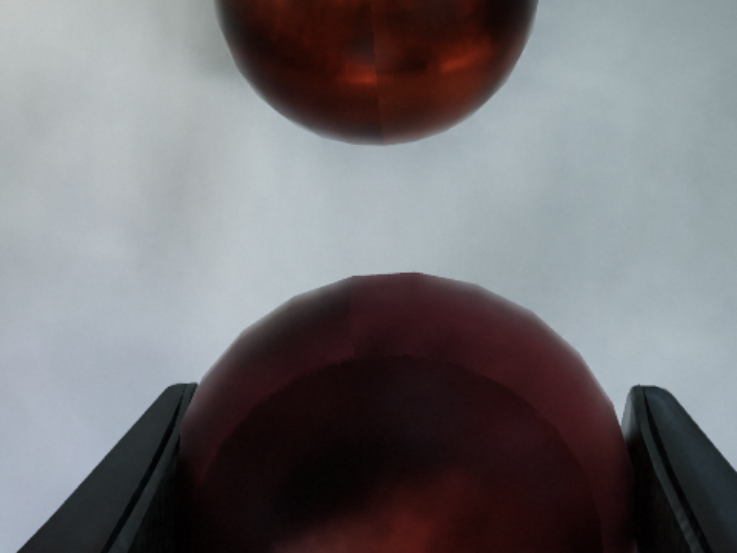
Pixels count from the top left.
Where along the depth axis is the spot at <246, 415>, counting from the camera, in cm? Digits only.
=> 8.6
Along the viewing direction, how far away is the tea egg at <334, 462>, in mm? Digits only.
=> 80
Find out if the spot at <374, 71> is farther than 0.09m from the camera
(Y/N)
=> Y
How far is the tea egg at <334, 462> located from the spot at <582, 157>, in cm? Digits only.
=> 11.1
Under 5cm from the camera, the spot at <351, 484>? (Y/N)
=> N
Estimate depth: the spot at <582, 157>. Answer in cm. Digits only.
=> 17.7
